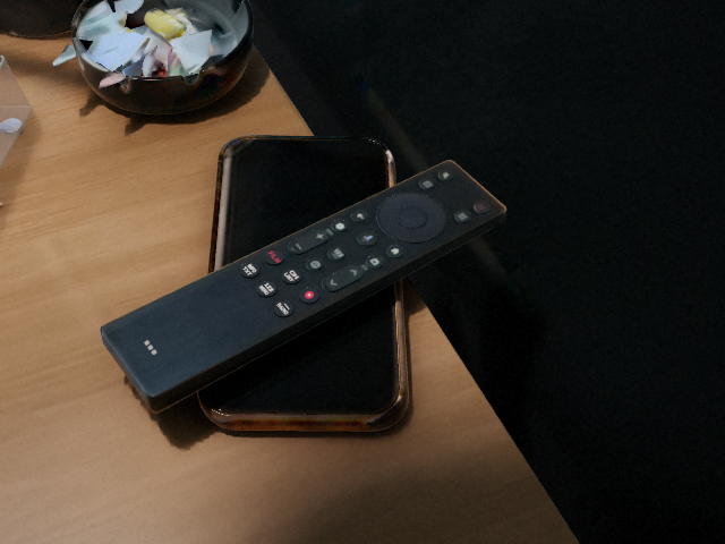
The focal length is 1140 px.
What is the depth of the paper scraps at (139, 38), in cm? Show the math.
Actual size ≈ 5.8 cm
Edges: (89, 46), (198, 30)
Size in the image = √((198 - 89)² + (46 - 30)²) = 110 px
Distance from the camera = focal length × actual size / size in the image = 1140 × 5.8 / 110 = 60.1 cm
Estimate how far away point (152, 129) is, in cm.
56.7
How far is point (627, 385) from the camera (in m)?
0.525
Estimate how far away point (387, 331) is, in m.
0.474
